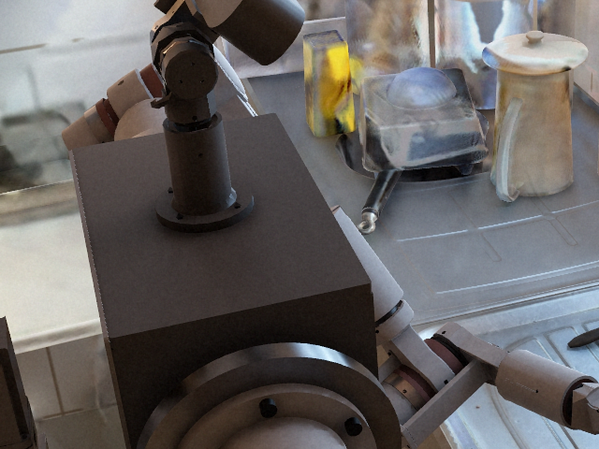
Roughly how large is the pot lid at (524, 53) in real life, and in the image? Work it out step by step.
Actual size ≈ 15.7 cm
Opposite edges: (482, 53), (587, 53)
Size in pixels = 587 − 482 = 105 px
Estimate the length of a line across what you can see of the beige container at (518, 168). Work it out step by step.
Actual size ≈ 12.1 cm
Opposite edges: (493, 136), (571, 137)
Size in pixels = √((571 − 493)² + (137 − 136)²) = 78 px
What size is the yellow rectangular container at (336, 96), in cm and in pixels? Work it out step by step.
Actual size ≈ 17.9 cm
Opposite edges: (321, 31), (332, 135)
Size in pixels = √((332 − 321)² + (135 − 31)²) = 105 px
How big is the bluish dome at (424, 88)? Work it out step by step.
Actual size ≈ 11.0 cm
Opposite edges: (388, 88), (455, 88)
Size in pixels = 455 − 388 = 67 px
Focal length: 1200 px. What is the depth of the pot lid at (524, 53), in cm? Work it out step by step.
Depth = focal length × actual size ÷ size in pixels = 1200 × 15.7 ÷ 105 = 179.4 cm
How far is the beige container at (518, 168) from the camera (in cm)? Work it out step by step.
Depth = focal length × actual size ÷ size in pixels = 1200 × 12.1 ÷ 78 = 186.2 cm
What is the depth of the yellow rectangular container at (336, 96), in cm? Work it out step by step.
Depth = focal length × actual size ÷ size in pixels = 1200 × 17.9 ÷ 105 = 204.6 cm
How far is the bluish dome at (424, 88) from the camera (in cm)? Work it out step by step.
Depth = focal length × actual size ÷ size in pixels = 1200 × 11.0 ÷ 67 = 197.0 cm
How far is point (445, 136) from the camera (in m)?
1.897
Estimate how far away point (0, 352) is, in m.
0.819
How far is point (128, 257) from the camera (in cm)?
78.2
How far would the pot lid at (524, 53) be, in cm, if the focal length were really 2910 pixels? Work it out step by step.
Depth = focal length × actual size ÷ size in pixels = 2910 × 15.7 ÷ 105 = 435.1 cm
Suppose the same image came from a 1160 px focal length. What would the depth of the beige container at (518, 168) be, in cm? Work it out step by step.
Depth = focal length × actual size ÷ size in pixels = 1160 × 12.1 ÷ 78 = 179.9 cm
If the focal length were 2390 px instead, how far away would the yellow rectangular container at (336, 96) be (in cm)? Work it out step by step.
Depth = focal length × actual size ÷ size in pixels = 2390 × 17.9 ÷ 105 = 407.4 cm
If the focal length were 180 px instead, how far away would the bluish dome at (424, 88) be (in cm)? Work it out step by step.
Depth = focal length × actual size ÷ size in pixels = 180 × 11.0 ÷ 67 = 29.6 cm
